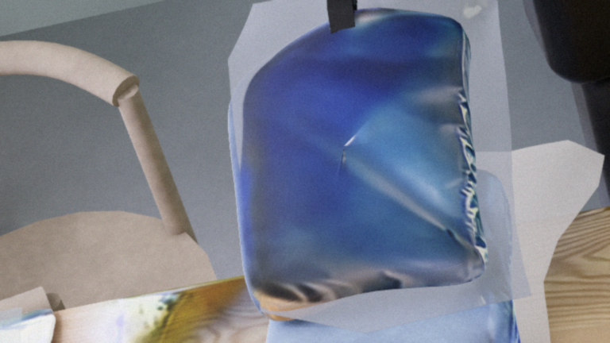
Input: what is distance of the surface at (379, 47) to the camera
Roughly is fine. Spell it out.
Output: two hundred fifty-three centimetres
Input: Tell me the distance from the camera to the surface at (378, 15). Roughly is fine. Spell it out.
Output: two hundred fifty-five centimetres
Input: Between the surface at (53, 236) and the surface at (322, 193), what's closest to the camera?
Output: the surface at (322, 193)
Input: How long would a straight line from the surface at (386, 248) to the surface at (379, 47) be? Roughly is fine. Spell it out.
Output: twenty-five centimetres
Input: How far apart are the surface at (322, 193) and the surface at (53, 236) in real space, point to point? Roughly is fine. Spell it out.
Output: seventy-nine centimetres
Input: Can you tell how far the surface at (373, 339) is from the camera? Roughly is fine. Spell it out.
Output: two hundred thirty-eight centimetres
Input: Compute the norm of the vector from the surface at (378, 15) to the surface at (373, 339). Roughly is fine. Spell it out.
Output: thirty-seven centimetres
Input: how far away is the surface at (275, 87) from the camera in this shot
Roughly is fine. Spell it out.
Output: two hundred fifty-five centimetres
